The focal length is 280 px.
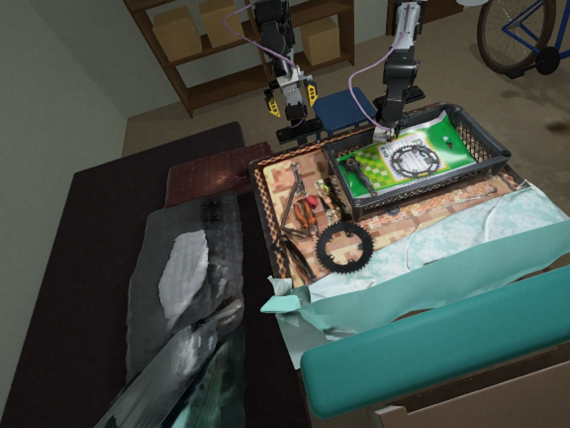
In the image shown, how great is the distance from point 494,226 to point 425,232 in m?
0.197

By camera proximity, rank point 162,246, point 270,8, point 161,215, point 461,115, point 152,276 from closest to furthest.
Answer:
point 270,8, point 461,115, point 152,276, point 162,246, point 161,215

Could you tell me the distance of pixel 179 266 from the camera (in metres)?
1.102

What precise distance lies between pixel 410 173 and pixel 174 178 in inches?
43.92

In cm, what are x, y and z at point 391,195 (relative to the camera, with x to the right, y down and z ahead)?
(31.9, -5.5, 83.0)

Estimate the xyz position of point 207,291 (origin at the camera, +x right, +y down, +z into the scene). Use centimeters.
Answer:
(-28.3, 28.4, 104.3)

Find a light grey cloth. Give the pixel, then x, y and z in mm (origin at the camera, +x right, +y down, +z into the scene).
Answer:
(188, 249), at (-385, 141, 1143)

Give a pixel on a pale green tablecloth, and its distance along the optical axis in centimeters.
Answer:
[320, 308], 65.8 centimeters

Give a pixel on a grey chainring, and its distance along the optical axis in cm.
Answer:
(429, 173), 95.4 cm

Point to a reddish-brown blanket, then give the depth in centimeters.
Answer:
[190, 179], 142.9 centimeters

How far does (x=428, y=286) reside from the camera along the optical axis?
0.653m

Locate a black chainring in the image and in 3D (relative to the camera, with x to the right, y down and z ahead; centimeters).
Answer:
[347, 267], at (19.0, 16.3, 84.2)

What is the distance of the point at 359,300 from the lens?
2.099ft

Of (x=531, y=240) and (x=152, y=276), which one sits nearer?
(x=531, y=240)

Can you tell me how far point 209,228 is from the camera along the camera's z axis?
1.218 metres

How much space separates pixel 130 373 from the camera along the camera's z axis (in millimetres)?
1023

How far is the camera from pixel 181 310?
1009 millimetres

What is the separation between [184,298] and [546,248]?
1083mm

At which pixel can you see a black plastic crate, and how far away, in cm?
(356, 206), 83.5 cm

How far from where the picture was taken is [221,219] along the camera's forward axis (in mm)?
1266

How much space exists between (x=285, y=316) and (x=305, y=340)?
0.088m

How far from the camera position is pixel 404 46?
0.739 meters

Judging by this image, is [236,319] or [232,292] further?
[232,292]
